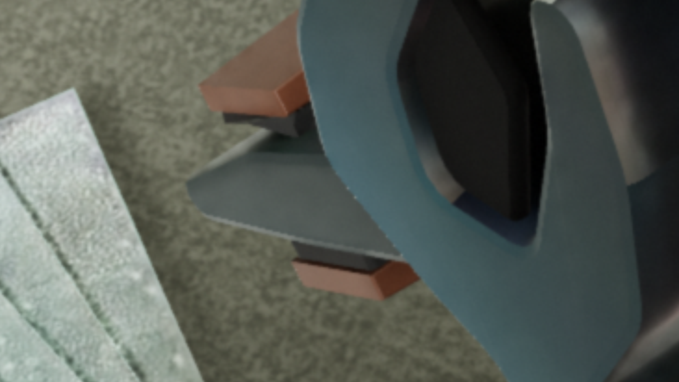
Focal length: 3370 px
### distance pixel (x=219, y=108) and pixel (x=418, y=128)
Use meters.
0.07

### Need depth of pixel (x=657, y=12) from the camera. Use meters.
0.38

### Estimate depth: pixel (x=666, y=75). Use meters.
0.38

